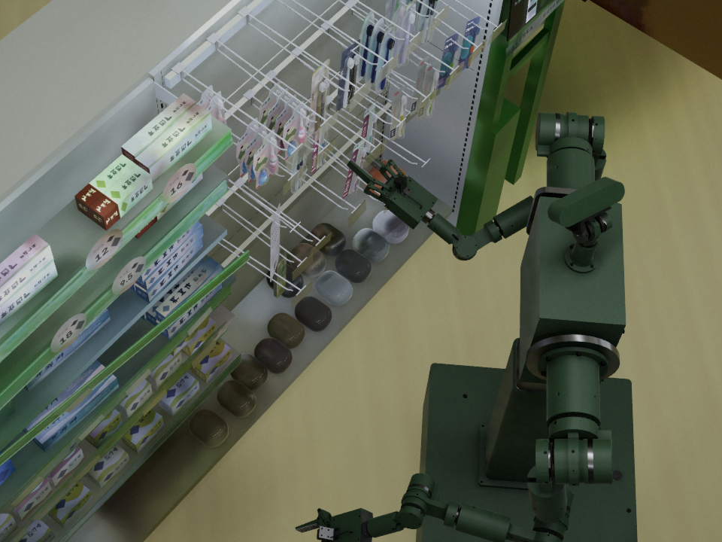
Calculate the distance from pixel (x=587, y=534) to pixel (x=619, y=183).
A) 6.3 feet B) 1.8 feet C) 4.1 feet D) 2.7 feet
C) 4.1 feet
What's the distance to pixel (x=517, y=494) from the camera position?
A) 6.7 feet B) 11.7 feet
B) 11.7 feet
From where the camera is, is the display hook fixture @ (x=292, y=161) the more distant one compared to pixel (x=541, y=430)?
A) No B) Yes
A) No
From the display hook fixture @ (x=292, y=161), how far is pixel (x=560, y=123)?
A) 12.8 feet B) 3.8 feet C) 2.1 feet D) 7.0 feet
C) 2.1 feet
